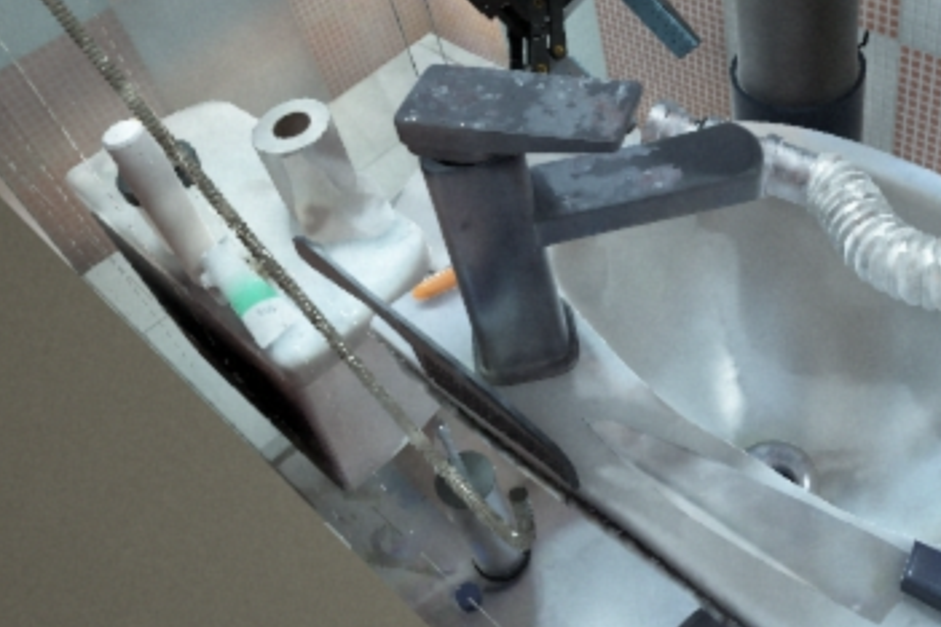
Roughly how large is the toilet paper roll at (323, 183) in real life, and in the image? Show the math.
True size ~ 18.2 cm
Opposite edges: (274, 107), (360, 238)
Apparent size = sqrt((360 - 274)**2 + (238 - 107)**2) = 157 px
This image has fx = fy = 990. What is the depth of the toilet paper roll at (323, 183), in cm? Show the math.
Distance = focal length * true size / apparent size = 990 * 18.2 / 157 = 114.8 cm
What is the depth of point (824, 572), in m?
0.472
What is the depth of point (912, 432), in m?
0.649
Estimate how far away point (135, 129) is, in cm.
98.8
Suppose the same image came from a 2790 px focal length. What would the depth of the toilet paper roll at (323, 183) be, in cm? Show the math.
Distance = focal length * true size / apparent size = 2790 * 18.2 / 157 = 323.4 cm
